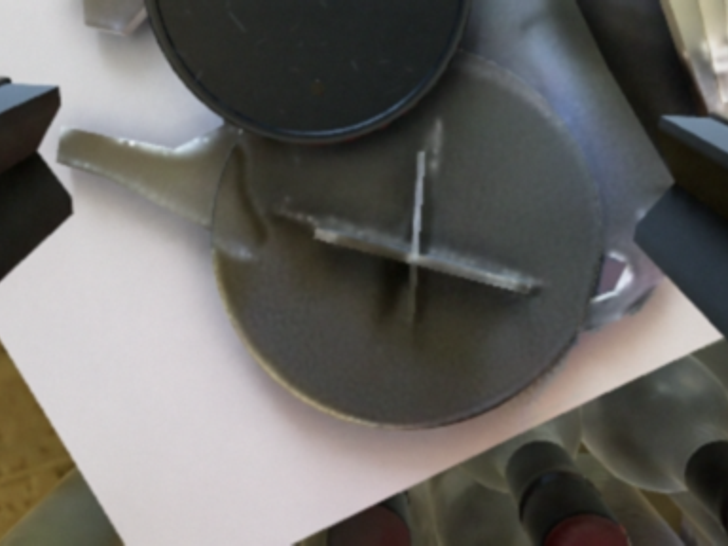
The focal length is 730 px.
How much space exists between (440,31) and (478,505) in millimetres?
296

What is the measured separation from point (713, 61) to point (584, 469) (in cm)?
44.9

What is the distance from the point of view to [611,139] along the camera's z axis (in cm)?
18.1

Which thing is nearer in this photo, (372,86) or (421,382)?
(372,86)

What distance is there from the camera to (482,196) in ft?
0.596

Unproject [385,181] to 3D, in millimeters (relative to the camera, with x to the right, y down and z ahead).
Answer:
(5, -23, 182)

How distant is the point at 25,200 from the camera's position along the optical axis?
10.2 cm

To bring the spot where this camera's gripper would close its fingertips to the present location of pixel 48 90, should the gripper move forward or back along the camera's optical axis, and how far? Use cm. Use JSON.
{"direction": "back", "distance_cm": 2.5}

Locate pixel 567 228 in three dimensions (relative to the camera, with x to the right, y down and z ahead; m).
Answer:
(0.050, -0.011, 0.182)

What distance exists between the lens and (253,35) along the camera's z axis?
16.3cm

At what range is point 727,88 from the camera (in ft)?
0.573

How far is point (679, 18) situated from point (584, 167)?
0.042 metres

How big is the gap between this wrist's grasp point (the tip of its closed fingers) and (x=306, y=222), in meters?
0.059

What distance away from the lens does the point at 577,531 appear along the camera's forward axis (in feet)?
0.809

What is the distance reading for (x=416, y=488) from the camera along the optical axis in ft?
1.366

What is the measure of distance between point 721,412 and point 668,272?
0.284 metres

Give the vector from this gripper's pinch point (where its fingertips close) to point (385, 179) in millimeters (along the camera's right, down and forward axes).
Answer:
(7, 0, 54)

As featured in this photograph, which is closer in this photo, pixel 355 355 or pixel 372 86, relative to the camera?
pixel 372 86

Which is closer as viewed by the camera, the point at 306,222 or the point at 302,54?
the point at 302,54

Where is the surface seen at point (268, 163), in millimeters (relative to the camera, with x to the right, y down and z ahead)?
(-24, -27, 183)

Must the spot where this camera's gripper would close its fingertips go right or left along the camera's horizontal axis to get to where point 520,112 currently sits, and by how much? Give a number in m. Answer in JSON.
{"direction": "right", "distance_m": 0.039}

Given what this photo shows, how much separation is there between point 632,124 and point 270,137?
8.9cm

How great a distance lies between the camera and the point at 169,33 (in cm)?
16.1

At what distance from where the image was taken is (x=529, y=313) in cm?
18.5

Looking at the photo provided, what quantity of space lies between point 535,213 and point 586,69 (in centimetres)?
3.7
